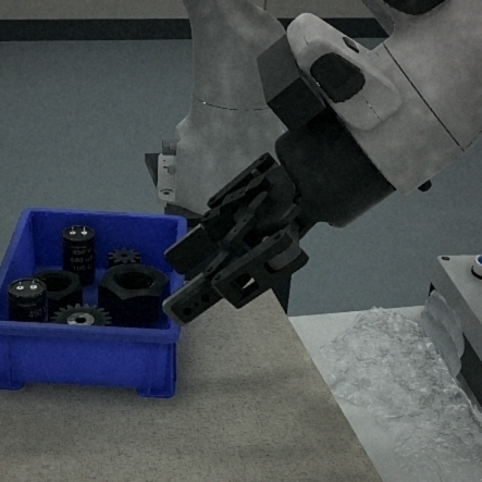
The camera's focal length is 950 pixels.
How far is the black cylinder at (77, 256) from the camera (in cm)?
86.4
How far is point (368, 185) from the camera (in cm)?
59.8
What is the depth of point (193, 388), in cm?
74.2
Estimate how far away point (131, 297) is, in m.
0.791
